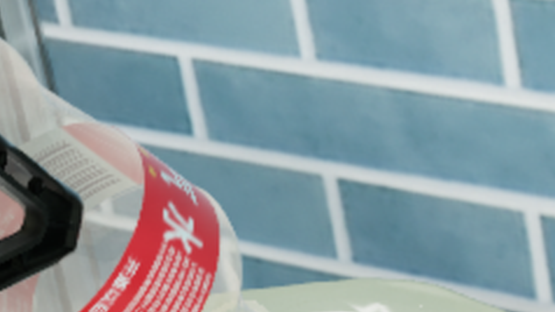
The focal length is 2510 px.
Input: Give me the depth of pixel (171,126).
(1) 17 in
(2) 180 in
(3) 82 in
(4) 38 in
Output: (4)
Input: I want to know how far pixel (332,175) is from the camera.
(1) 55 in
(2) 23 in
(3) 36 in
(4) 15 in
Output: (3)
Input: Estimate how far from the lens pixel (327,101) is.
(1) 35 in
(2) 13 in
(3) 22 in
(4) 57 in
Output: (1)
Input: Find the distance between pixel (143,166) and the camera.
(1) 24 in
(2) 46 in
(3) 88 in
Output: (1)
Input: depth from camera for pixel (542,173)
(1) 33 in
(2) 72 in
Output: (1)
